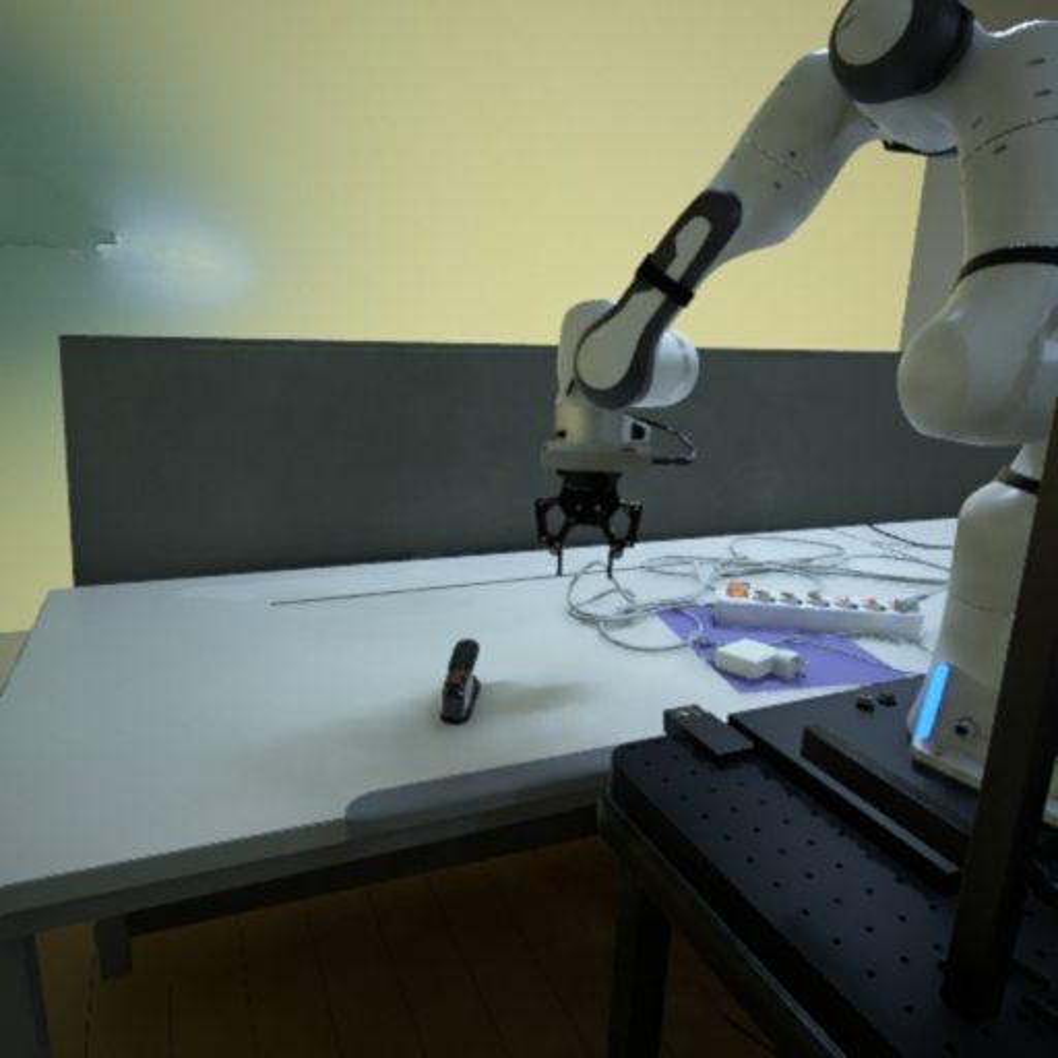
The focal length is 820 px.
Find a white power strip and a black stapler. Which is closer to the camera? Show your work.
White power strip: at (852, 610), depth ≈ 125.8 cm
Black stapler: at (463, 662), depth ≈ 98.9 cm
Comparison: 98.9 < 125.8
Closer to the camera: black stapler
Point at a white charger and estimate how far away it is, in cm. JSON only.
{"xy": [790, 666], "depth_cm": 109.3}
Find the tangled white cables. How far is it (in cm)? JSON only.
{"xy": [614, 618], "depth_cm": 126.3}
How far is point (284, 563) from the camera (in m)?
1.477
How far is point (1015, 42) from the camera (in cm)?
67.2
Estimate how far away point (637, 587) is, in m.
1.456
